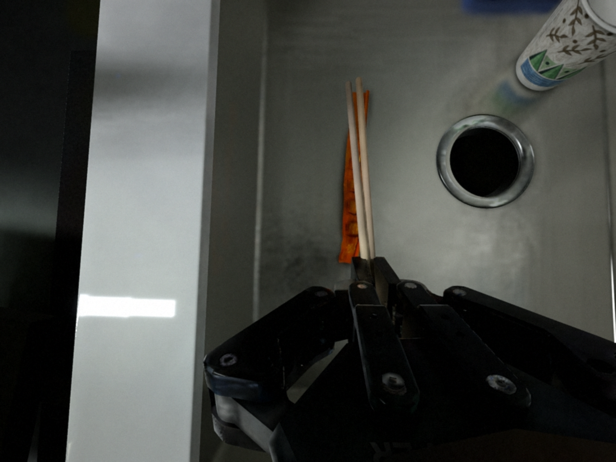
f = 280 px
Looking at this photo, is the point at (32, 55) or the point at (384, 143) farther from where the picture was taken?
the point at (32, 55)

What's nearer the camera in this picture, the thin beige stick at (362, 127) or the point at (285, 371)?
the point at (285, 371)

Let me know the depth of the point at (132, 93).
19.1 cm

